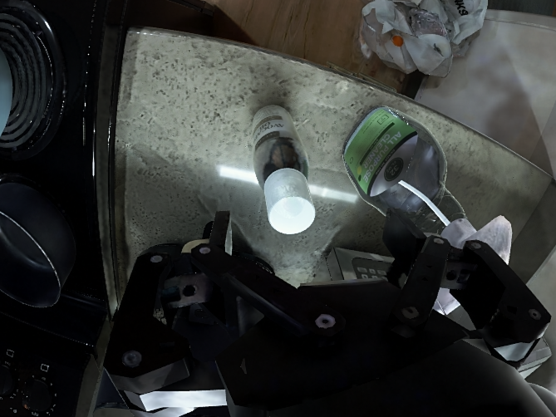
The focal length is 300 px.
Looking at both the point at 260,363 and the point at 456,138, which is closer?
the point at 260,363

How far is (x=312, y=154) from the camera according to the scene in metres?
0.41

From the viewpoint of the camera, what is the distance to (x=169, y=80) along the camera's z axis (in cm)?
33.9

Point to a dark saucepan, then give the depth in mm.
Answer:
[18,250], 385 mm

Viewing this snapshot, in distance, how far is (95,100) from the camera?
0.29 meters

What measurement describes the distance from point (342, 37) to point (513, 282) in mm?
1229

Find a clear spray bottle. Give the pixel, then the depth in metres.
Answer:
(403, 151), 0.287 metres

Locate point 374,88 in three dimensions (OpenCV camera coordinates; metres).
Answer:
(0.130, -0.160, 0.367)

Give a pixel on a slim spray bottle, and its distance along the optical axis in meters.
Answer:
(270, 148), 0.256 meters

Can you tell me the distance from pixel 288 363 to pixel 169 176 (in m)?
0.39

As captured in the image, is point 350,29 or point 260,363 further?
point 350,29

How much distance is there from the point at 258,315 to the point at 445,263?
70 mm

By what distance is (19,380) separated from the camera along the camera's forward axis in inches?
11.62

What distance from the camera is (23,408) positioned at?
27.0cm

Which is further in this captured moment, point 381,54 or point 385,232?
point 381,54

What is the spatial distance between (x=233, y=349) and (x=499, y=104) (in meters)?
0.94

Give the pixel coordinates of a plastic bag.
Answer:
(417, 30)

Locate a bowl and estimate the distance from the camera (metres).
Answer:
(2, 71), 0.194 metres

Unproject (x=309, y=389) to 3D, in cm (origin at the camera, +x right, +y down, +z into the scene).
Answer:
(0.8, 4.4, 6.3)

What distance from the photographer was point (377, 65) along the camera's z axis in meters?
1.14

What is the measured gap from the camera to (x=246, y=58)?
33.3cm

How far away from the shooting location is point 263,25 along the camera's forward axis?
3.355ft
